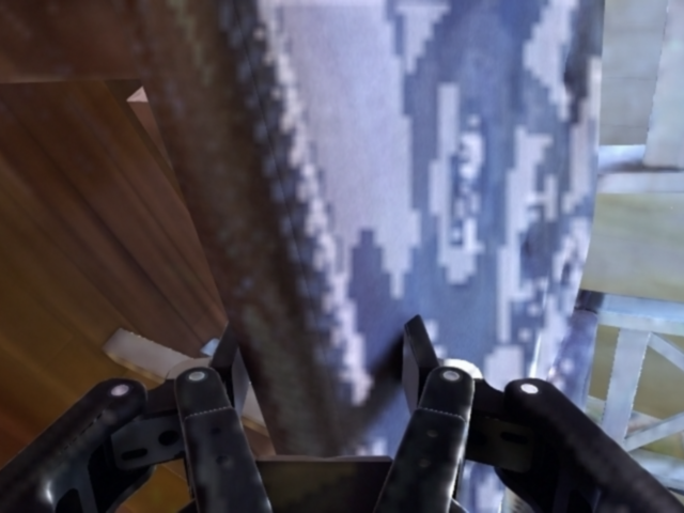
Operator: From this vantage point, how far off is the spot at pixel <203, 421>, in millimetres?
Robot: The depth is 107 millimetres.
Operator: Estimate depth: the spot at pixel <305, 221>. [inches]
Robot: Estimated at 4.6 inches.
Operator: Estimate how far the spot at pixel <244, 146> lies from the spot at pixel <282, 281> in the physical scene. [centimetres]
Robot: Approximately 3.5 centimetres.
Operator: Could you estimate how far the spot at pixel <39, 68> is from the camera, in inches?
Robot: The depth is 7.2 inches.
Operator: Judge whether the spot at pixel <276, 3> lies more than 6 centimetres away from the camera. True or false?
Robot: true
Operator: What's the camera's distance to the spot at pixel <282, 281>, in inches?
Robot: Somewhere near 4.8 inches.
